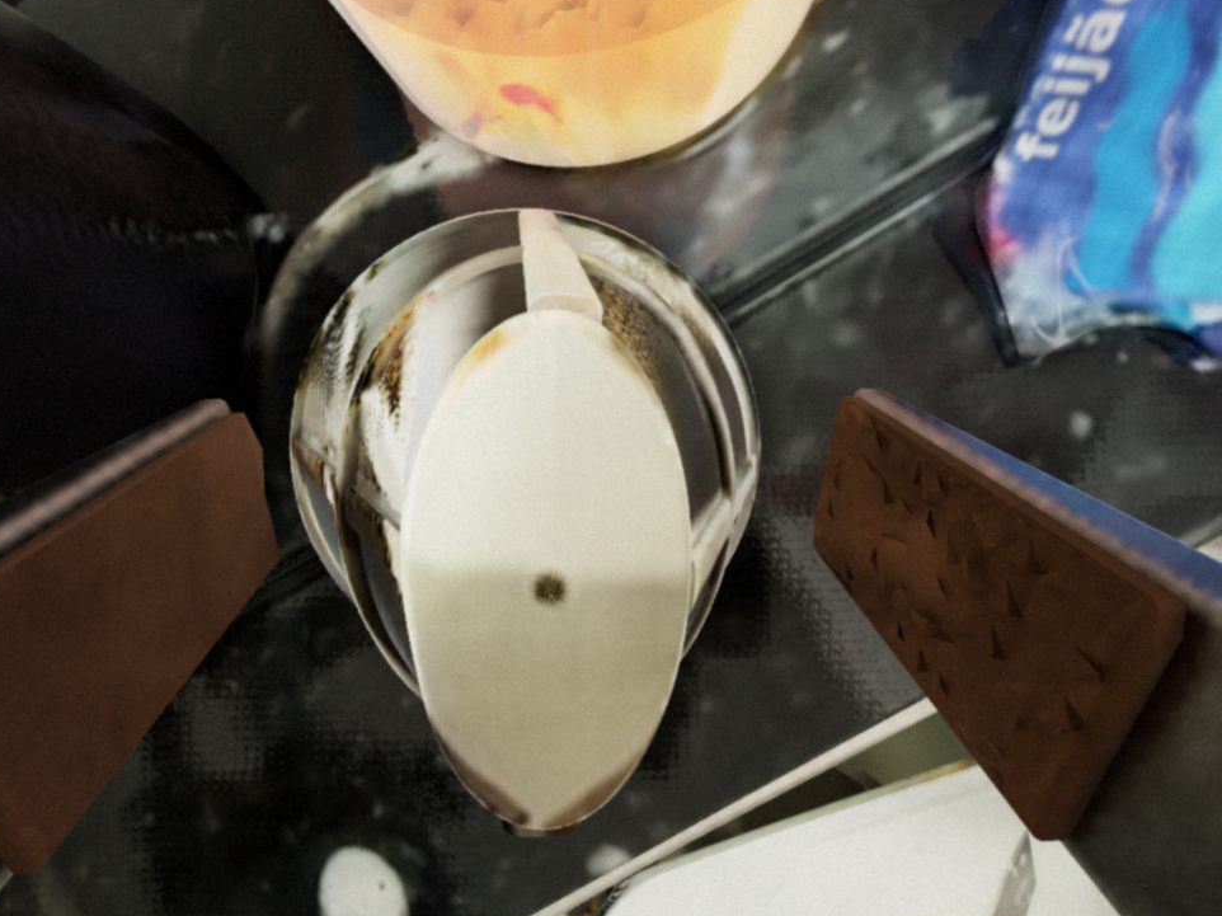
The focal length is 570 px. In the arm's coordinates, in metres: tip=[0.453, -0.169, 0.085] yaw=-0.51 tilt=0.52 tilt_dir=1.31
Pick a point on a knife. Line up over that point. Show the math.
Knife: at (1019, 889)
Going straight down, the gripper lands at: (594, 494)
Gap right in the picture ≈ 0.178 m
Gap up in the picture ≈ -0.180 m
Picture right, in the arm's axes = (cos(yaw), sin(yaw)) = (cos(-0.51), sin(-0.51)) = (0.873, -0.488)
Picture up, in the arm's axes = (-sin(yaw), cos(yaw)) = (0.488, 0.873)
Move = gap right * picture right + gap up * picture up = 0.178 * (0.873, -0.488) + (-0.180) * (0.488, 0.873) = (0.068, -0.244) m
Target = tip + move = (0.453, -0.169) + (0.068, -0.244) = (0.521, -0.413) m
Length of the move = sqrt(0.068^2 + (-0.244)^2) = 0.253 m
Lined up already (within 0.02 m)? 0.253 >= 0.02, so no
